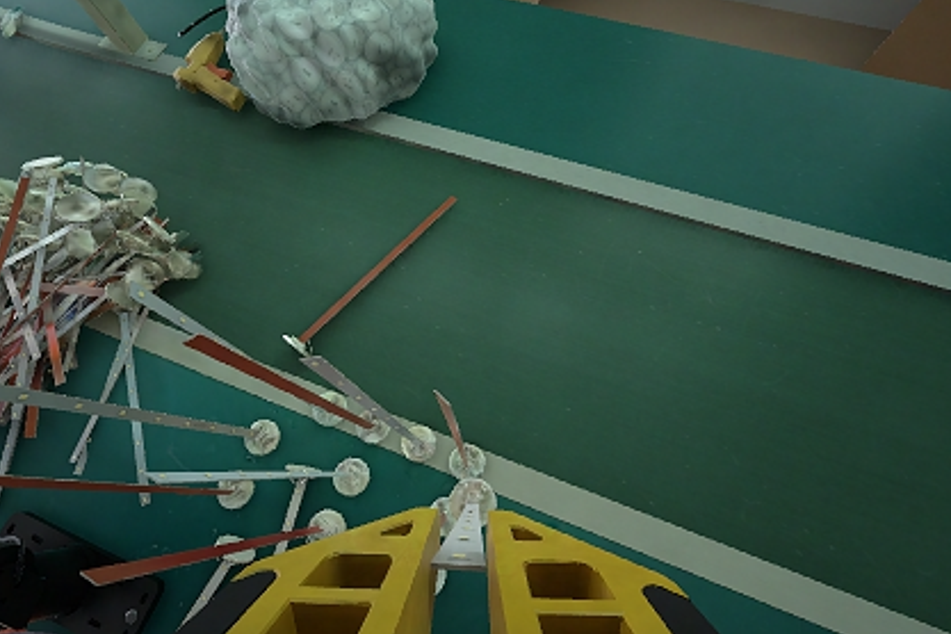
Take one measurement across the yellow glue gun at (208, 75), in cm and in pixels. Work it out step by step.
True size ≈ 8.2 cm
Endpoints: (176, 85), (227, 70)
Apparent size = √((227 − 176)² + (85 − 70)²) = 53 px
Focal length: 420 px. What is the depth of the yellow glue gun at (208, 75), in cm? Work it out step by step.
Depth = focal length × true size ÷ apparent size = 420 × 8.2 ÷ 53 = 65.0 cm
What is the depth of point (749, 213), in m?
0.558
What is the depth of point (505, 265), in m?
0.560
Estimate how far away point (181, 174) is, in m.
0.637
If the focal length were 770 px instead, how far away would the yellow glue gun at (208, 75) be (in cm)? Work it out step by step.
Depth = focal length × true size ÷ apparent size = 770 × 8.2 ÷ 53 = 119.1 cm
